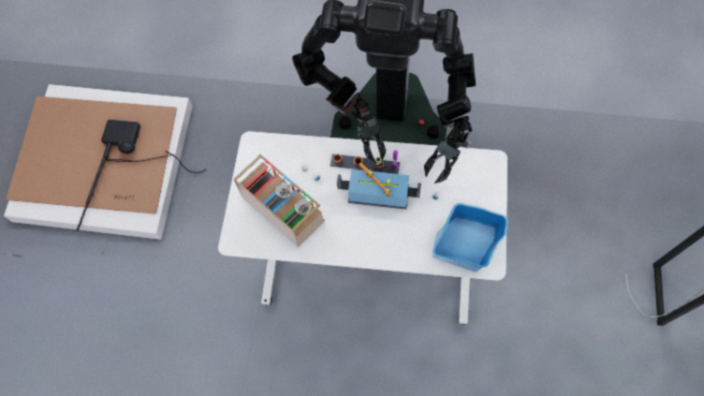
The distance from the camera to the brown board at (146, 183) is 3.68 m.
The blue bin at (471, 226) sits 2.76 m from the camera.
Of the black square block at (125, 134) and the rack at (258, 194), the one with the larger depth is the black square block.
